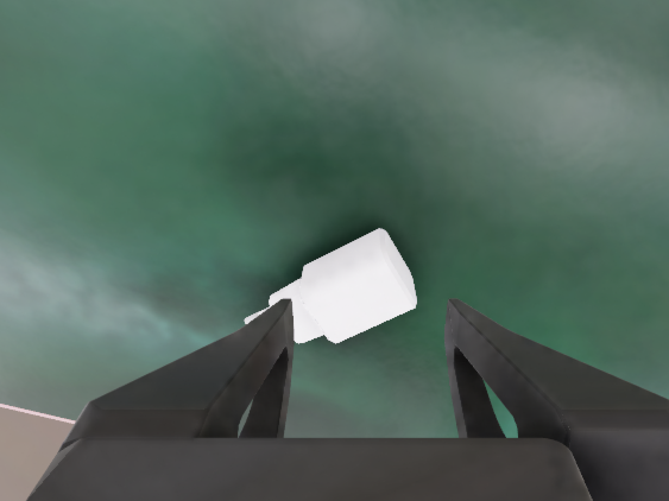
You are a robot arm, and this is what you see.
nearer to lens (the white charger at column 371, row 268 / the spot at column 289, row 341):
The spot at column 289, row 341.
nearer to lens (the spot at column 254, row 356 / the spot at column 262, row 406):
The spot at column 254, row 356.
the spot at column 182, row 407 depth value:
0.077 m.
